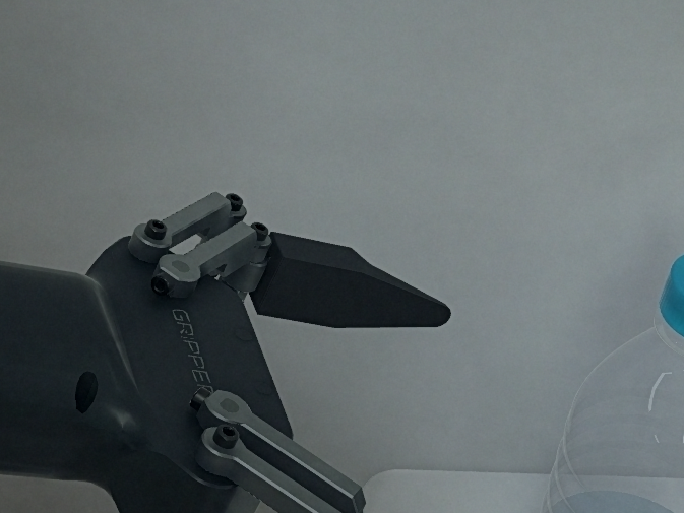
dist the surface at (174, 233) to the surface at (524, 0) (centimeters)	23.6
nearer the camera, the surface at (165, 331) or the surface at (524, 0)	surface at (165, 331)
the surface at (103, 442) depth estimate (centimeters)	38.3
